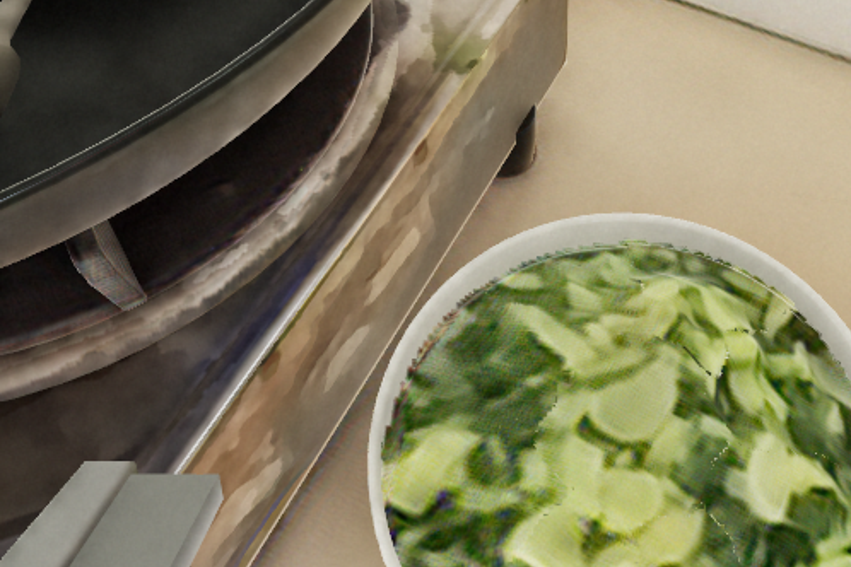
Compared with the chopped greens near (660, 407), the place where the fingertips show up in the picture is lower.
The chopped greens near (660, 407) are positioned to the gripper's right.
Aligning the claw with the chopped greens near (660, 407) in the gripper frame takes 3 centimetres to the right and 9 centimetres down.
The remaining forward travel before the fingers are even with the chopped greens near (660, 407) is 13 centimetres.
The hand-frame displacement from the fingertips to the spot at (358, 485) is 7 centimetres to the left, 16 centimetres down and 19 centimetres forward.
